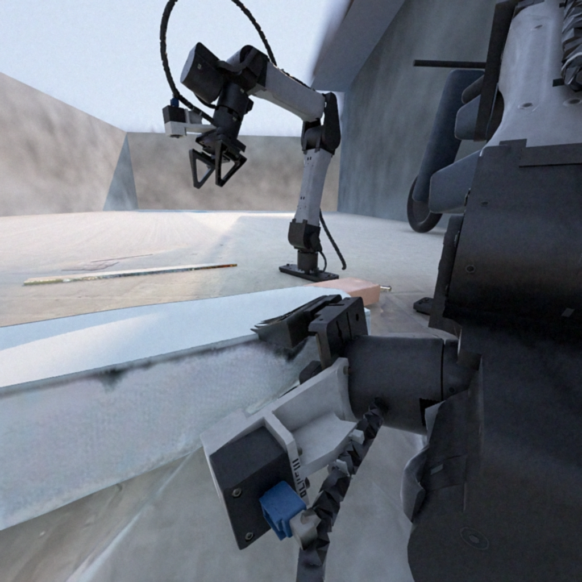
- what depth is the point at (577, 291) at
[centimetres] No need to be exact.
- 10cm
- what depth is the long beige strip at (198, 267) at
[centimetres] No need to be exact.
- 88cm
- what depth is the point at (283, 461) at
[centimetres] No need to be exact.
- 11cm
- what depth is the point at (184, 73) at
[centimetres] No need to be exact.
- 49cm
